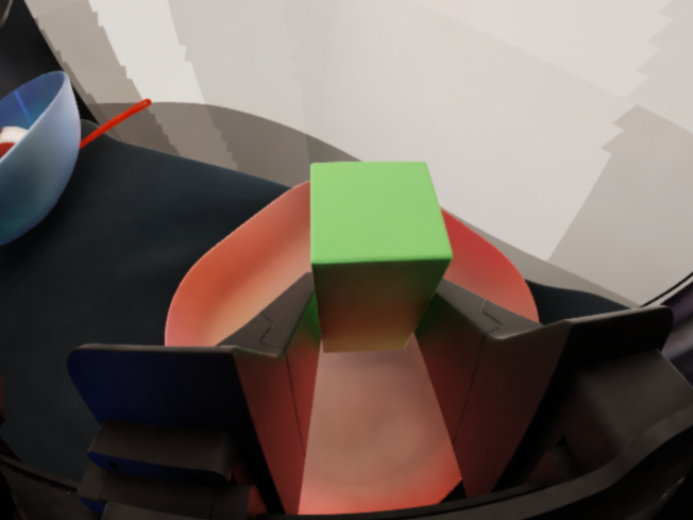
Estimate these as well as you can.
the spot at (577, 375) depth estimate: 42 millimeters
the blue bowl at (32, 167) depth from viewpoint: 133 millimeters
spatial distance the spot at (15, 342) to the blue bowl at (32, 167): 104 millimeters
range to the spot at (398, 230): 70 millimeters
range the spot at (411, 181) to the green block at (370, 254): 23 millimeters
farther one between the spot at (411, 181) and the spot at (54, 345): the spot at (54, 345)
